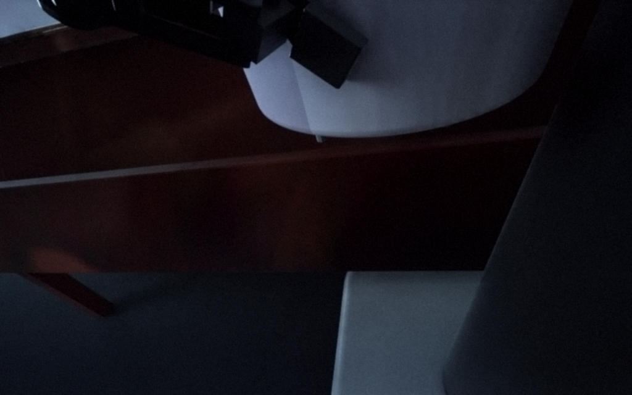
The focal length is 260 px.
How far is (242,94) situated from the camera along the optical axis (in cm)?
27.5

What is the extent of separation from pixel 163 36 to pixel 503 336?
10.96 inches

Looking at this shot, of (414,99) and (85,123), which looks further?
(85,123)

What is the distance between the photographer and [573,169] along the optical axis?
0.118 meters

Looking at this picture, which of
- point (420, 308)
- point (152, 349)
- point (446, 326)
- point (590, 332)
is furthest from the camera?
point (152, 349)

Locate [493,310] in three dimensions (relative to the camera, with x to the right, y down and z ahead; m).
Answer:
(0.144, 0.092, 0.211)

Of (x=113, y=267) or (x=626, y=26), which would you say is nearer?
(x=626, y=26)

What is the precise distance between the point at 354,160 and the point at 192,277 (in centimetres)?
92.2

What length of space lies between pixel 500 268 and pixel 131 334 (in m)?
1.076

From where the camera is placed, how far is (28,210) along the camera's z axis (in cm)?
43.2

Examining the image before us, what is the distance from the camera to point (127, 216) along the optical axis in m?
0.415

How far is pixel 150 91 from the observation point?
28.4cm

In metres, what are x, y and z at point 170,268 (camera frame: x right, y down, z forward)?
(-0.290, 0.141, 0.517)

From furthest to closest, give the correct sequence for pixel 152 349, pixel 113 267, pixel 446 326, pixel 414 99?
pixel 152 349 → pixel 113 267 → pixel 446 326 → pixel 414 99

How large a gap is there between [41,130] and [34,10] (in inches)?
12.15

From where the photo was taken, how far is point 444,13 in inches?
2.85

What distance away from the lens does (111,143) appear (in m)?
0.340

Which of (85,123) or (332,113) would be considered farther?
(85,123)

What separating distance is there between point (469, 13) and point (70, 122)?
0.432 meters

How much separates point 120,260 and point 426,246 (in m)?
0.571

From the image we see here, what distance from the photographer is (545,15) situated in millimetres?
82

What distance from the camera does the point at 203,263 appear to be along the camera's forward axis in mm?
489

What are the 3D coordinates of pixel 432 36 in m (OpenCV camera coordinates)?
(0.034, -0.047, 0.076)
